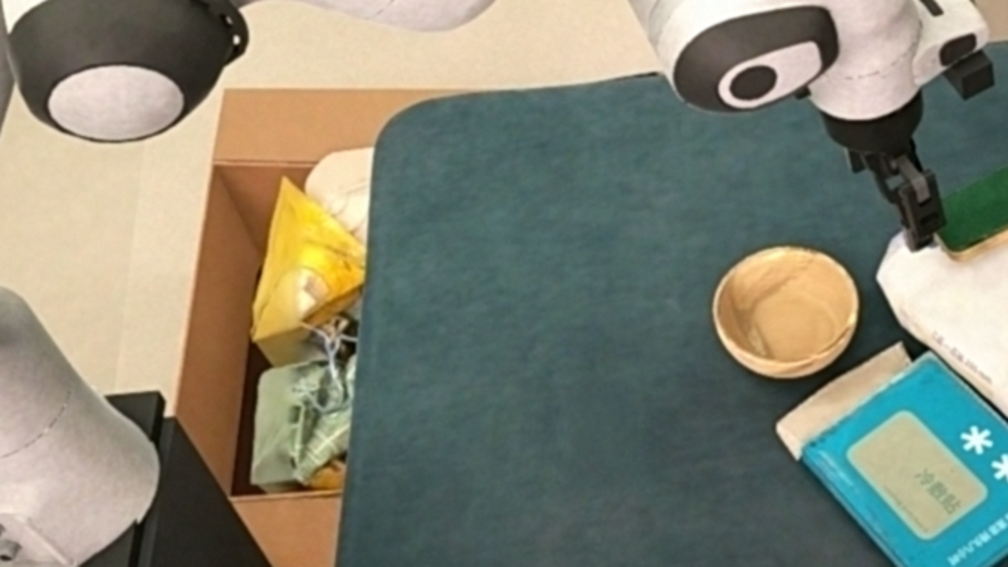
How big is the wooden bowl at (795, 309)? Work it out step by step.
Actual span ≈ 11.5 cm
Edges: (714, 312), (857, 312)
Span in the image = 857 − 714 = 143 px
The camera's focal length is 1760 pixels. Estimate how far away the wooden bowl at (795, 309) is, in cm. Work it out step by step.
Distance from the camera = focal length × actual span / span in the image = 1760 × 11.5 / 143 = 141.5 cm
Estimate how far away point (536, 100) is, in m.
1.64
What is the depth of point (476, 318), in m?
1.49
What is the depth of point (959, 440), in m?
1.35
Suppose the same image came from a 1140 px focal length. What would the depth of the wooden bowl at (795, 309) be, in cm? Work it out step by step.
Distance from the camera = focal length × actual span / span in the image = 1140 × 11.5 / 143 = 91.7 cm
